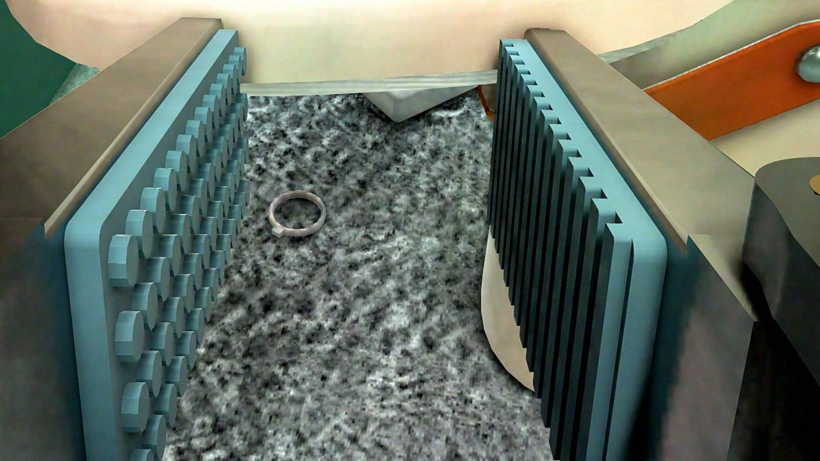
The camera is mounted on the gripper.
Ignore everything else; how wide is the ring in centimeters?

2.0

Estimate the camera's range to the ring. (in centimeters)

33.2

